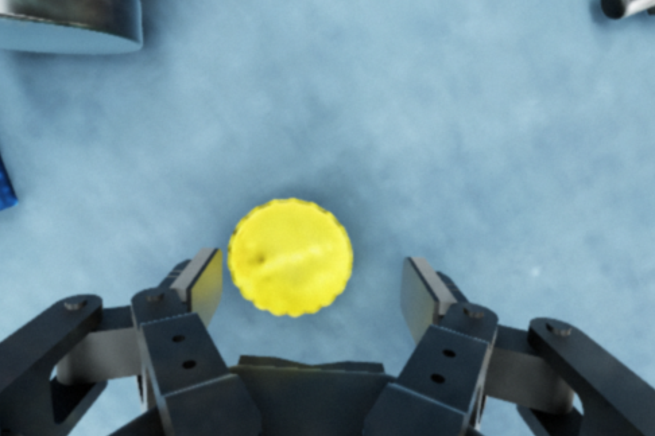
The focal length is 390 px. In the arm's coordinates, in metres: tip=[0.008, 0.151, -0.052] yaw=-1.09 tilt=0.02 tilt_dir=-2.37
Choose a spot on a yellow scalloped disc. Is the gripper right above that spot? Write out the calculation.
Yellow scalloped disc: pixel (286, 276)
Going straight down, the gripper lands at: (311, 256)
Gap right in the image ≈ -0.010 m
Gap up in the image ≈ -0.008 m
Image right, in the arm's axes = (cos(yaw), sin(yaw)) = (cos(-1.09), sin(-1.09)) = (0.462, -0.887)
Image up, in the arm's axes = (-sin(yaw), cos(yaw)) = (0.887, 0.462)
Move = gap right · image right + gap up · image up = -0.010 · (0.462, -0.887) + (-0.008) · (0.887, 0.462) = (-0.012, 0.005) m
New position = tip + move = (0.008, 0.151) + (-0.012, 0.005) = (-0.004, 0.156) m
Length of the move = √((-0.012)² + 0.005²) = 0.013 m
Lined up (within 0.02 m)? 0.013 < 0.02, so yes
